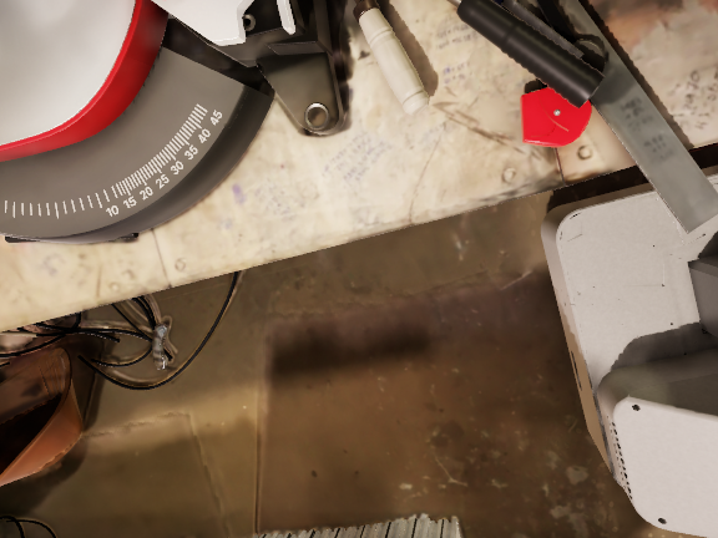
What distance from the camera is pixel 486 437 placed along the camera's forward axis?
4.126 ft

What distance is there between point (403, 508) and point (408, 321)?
44.1 cm

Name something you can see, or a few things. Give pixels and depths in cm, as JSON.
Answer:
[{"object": "reddish-brown container", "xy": [28, 431], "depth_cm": 145.5}, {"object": "dark bar", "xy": [551, 11], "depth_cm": 41.5}]

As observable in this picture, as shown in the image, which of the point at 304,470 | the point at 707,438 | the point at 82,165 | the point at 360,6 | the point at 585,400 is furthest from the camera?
the point at 304,470

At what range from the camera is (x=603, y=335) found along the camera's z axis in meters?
0.942

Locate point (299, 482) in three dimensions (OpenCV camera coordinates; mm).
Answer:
(-139, 505, 1351)

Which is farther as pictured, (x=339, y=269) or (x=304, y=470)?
(x=304, y=470)

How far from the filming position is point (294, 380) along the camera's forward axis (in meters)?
1.317

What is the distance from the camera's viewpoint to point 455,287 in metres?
1.224

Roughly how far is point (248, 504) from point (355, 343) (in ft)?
1.609

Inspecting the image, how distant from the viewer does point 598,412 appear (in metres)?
0.960

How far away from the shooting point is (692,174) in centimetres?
42.1

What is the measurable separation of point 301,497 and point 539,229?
32.48 inches

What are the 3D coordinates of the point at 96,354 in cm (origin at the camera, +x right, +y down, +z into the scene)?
(-63.7, 20.8, 139.7)

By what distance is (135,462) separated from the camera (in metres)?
1.420

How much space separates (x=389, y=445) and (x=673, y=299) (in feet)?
2.233

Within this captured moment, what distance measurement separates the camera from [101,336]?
137.5 cm

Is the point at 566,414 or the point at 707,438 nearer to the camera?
the point at 707,438
